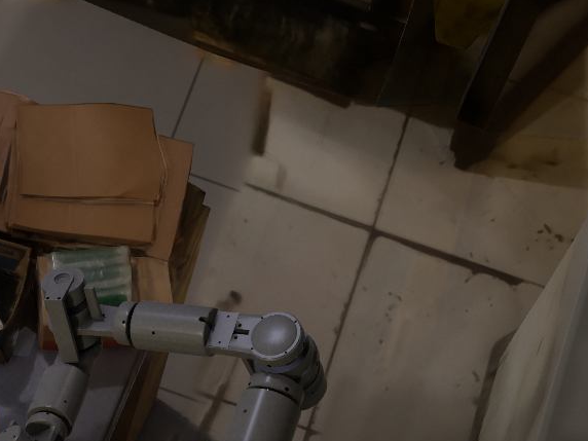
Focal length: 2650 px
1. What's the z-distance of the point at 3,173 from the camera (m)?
4.48 metres
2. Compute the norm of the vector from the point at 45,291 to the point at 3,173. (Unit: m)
0.60 metres
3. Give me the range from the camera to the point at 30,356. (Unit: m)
4.43 metres
